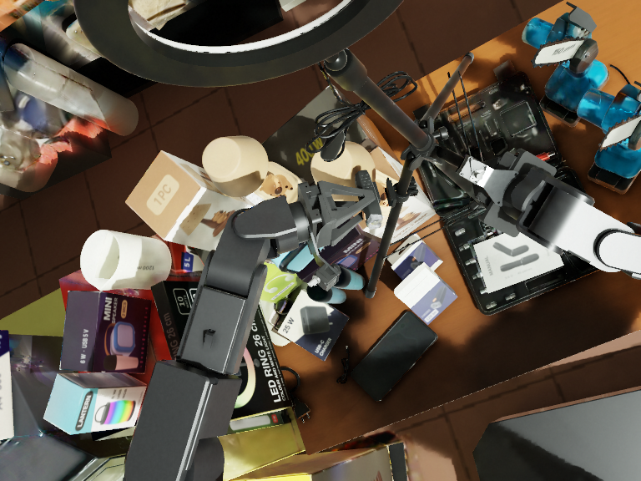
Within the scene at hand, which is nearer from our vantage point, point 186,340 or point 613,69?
point 186,340

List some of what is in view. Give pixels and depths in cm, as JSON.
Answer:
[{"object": "black ring light stand", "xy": [239, 60], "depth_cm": 61.9}, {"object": "white cup", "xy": [126, 257], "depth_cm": 123.1}, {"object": "lantern box", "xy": [100, 400], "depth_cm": 123.8}]

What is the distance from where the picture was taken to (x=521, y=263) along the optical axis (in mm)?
1279

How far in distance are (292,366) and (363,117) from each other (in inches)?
19.67

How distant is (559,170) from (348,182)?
43.0 centimetres

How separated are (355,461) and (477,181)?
1266 millimetres

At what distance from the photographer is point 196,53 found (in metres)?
0.602

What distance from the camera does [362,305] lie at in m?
1.401

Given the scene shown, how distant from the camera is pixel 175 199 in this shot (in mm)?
1113

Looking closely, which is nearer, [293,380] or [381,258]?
[381,258]

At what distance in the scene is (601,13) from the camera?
4.287 feet

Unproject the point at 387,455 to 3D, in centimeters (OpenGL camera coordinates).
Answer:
(20.0, -64.0, -218.6)

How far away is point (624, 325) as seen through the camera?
1219 millimetres

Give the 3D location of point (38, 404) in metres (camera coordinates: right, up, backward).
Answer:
(-0.534, -0.311, -1.390)

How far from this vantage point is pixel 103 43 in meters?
0.535

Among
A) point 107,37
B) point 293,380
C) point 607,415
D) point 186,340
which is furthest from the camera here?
point 607,415

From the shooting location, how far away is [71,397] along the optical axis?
3.954 ft

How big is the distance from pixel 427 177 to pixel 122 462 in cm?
85.4
